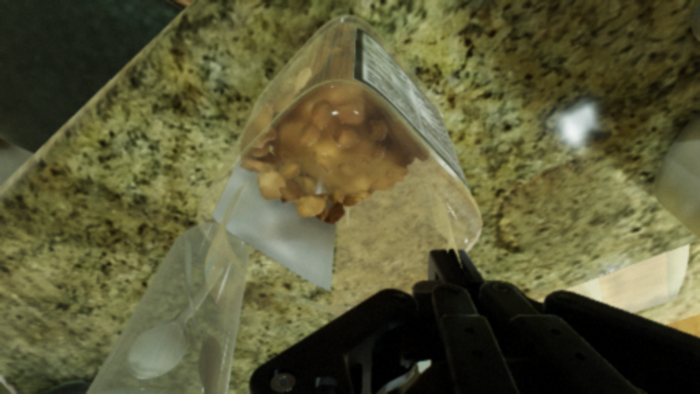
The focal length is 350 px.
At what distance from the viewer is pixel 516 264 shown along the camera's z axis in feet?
1.398

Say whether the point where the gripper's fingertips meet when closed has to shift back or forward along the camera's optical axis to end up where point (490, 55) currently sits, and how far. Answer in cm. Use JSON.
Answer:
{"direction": "forward", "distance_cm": 10.4}

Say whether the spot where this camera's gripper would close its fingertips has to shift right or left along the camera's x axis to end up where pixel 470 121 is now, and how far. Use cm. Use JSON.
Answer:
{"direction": "right", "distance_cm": 5.9}

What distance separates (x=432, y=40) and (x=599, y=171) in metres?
0.218

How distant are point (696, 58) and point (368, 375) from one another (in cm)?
35.6

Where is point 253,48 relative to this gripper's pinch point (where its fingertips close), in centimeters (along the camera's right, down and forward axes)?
(-11.5, -14.2, 9.4)

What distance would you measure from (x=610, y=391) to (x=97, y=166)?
1.233 feet

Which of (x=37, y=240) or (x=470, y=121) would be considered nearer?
(x=470, y=121)

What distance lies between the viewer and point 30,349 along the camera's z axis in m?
0.499

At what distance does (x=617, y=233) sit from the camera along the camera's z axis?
0.399m

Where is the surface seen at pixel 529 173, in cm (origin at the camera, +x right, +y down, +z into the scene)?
(17.3, -2.3, 34.1)

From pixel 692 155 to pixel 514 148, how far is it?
0.148 meters

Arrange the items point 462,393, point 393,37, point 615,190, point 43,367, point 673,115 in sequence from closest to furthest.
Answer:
point 462,393
point 393,37
point 673,115
point 615,190
point 43,367

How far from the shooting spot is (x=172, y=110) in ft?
0.939

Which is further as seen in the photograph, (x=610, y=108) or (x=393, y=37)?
(x=610, y=108)

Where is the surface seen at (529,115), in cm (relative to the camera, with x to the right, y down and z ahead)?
(15.3, -6.9, 30.2)

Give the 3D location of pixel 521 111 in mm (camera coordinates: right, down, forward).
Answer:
(145, -72, 300)

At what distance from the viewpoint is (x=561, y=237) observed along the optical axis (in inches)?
15.71

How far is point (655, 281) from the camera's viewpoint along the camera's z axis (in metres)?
0.615

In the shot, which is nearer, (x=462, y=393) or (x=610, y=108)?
(x=462, y=393)

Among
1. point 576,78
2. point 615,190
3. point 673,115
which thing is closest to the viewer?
point 576,78

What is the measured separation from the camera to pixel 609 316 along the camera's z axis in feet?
0.336

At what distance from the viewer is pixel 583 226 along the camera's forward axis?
1.278ft

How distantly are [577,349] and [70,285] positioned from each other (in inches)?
20.13

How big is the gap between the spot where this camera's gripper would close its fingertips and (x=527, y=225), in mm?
265

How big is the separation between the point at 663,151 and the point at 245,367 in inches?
23.49

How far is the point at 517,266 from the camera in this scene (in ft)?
1.404
